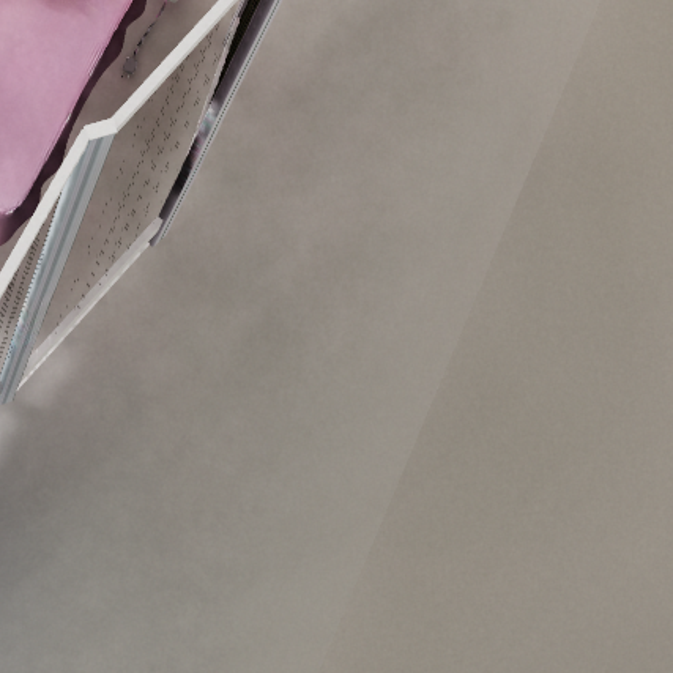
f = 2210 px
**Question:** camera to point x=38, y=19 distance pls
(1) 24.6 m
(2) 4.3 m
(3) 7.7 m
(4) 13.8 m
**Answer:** 2

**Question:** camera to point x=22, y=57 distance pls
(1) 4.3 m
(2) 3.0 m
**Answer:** 1

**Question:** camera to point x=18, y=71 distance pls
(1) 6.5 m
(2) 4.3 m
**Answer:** 2

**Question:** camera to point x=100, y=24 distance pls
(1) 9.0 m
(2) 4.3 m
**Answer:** 2

